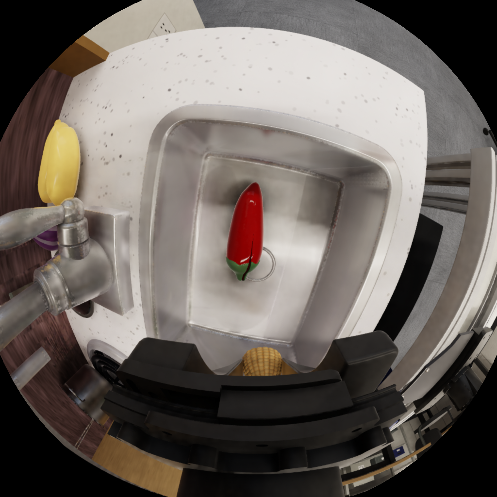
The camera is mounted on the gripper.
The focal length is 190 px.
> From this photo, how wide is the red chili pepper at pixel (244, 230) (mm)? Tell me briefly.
About 29 mm.
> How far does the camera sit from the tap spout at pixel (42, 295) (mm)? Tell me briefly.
Approximately 58 mm.
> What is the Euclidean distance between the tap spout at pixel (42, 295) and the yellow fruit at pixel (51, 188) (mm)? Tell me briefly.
About 89 mm.
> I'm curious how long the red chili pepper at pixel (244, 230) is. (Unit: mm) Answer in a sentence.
I'd put the red chili pepper at pixel (244, 230) at 87 mm.
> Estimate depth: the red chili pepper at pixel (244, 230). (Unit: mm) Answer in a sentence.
It's about 150 mm away.
